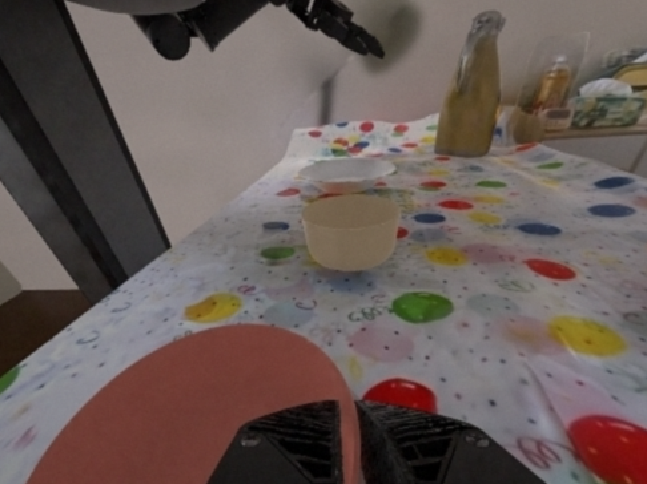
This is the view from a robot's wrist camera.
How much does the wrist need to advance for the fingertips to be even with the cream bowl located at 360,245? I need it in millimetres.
138 mm

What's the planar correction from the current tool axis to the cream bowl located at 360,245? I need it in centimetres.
3 cm to the right / 10 cm up

